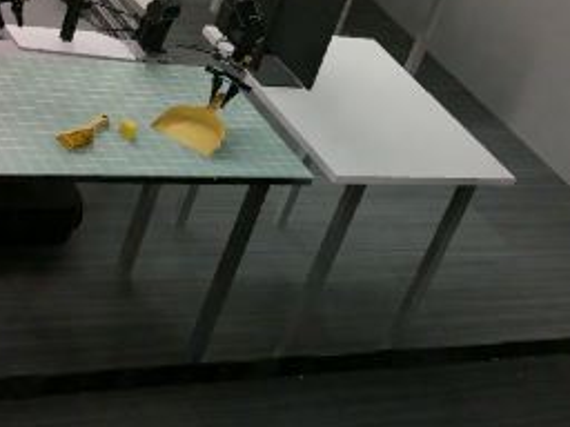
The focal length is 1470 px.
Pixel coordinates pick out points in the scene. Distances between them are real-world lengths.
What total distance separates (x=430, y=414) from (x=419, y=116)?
37.24 inches

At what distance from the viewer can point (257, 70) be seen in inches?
178.15

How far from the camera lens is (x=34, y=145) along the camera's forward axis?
371.1 centimetres

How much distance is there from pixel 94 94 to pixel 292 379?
1.130 m

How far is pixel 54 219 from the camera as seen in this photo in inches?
180.43

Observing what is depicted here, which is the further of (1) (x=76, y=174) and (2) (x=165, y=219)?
(2) (x=165, y=219)

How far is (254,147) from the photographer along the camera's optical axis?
4118mm

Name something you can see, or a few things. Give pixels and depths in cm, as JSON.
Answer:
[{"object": "yellow dustpan", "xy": [199, 132], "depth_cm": 406.8}, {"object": "yellow brush", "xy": [74, 136], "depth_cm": 378.5}]

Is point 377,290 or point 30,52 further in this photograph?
point 377,290

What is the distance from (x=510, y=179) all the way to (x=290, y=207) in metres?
1.031

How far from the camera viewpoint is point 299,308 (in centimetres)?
447.7

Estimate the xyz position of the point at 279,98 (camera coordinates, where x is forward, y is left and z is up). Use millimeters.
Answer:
(4440, 17, 345)

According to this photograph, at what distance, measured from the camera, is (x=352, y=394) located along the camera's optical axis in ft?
15.122

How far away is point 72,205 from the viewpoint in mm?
4606

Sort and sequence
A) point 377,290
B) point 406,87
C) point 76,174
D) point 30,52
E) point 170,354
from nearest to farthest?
point 76,174
point 30,52
point 170,354
point 406,87
point 377,290

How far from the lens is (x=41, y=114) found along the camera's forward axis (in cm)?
385.7

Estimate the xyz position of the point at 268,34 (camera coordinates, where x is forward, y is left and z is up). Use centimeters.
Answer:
(446.2, 5.1, 54.1)

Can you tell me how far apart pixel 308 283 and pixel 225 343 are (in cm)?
36.4
